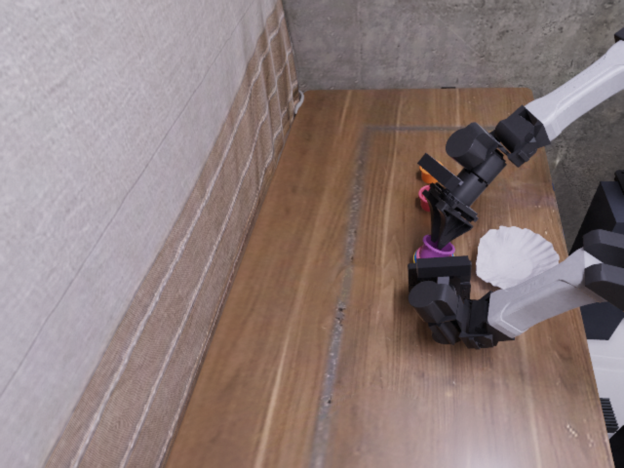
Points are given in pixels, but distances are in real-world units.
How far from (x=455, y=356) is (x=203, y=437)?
0.49 meters

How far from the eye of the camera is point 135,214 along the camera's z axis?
0.73 m

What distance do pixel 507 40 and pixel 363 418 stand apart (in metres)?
1.16

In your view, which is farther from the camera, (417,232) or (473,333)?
(417,232)

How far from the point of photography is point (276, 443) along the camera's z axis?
814 millimetres

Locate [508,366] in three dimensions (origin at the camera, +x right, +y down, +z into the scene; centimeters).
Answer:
(36.2, 24.3, 85.5)

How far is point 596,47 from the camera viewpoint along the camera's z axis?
1338 millimetres

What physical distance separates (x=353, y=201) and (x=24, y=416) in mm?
853

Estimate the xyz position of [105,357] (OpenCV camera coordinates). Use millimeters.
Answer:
(-297, 177, 667)

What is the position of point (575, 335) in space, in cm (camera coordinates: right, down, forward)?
(49.9, 19.3, 87.8)

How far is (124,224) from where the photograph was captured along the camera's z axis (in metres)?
0.70

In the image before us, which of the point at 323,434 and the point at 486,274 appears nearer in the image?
the point at 323,434

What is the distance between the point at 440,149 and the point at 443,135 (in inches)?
2.71

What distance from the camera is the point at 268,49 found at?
1296mm

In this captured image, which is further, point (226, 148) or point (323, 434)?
point (226, 148)

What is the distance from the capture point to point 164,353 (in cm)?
82.1

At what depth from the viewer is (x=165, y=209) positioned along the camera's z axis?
2.670ft

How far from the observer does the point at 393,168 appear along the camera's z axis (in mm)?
1270

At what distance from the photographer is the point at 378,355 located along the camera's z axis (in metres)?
0.90

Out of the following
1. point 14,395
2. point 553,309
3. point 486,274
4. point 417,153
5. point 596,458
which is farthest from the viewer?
point 417,153

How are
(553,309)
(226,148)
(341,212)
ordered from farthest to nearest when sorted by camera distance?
(341,212) > (226,148) > (553,309)

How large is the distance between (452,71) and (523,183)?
503 millimetres

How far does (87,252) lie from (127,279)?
10.2 centimetres
